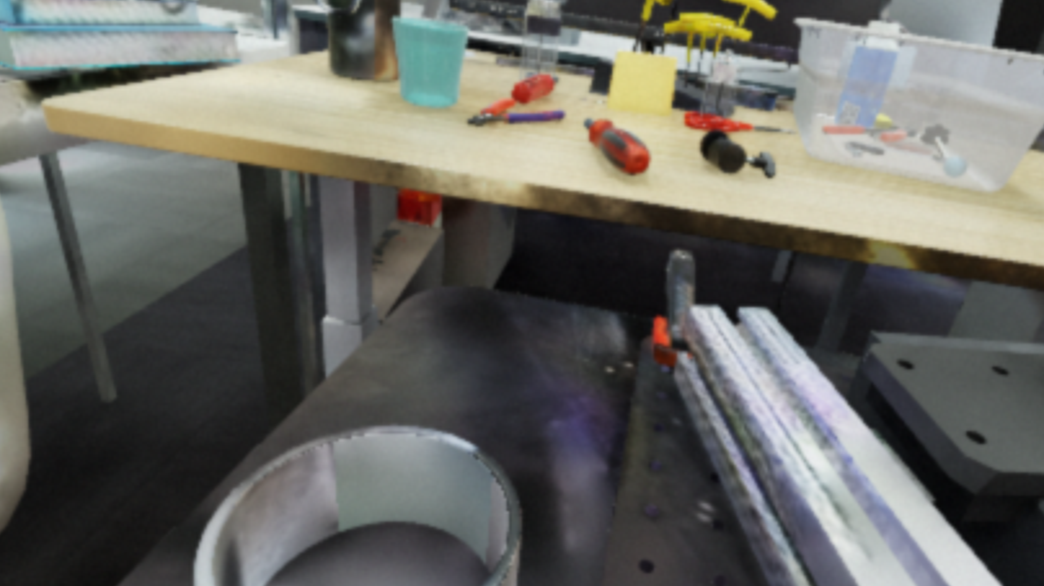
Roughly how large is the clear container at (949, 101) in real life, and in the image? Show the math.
Physical span ≈ 26.2 cm
Edge pixels: (796, 89), (1041, 128)
Span in pixels = √((1041 - 796)² + (128 - 89)²) = 248 px
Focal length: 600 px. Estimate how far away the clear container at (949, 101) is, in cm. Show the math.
Distance from the camera = focal length × physical span / span in pixels = 600 × 26.2 / 248 = 63.4 cm
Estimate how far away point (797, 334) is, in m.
1.992
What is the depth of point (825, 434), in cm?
22.3
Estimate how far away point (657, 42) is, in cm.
102.3
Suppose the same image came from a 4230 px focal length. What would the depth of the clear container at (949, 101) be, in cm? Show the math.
Distance from the camera = focal length × physical span / span in pixels = 4230 × 26.2 / 248 = 446.9 cm
